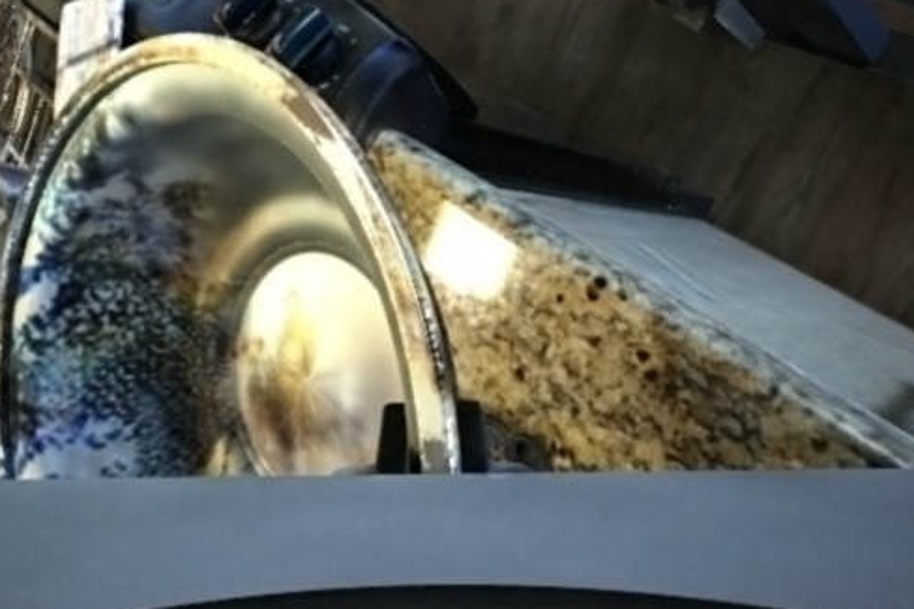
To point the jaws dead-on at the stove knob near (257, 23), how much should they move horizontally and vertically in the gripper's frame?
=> left: 5.3 inches / up: 4.3 inches
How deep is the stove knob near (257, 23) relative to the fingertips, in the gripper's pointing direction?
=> approx. 16.0 inches
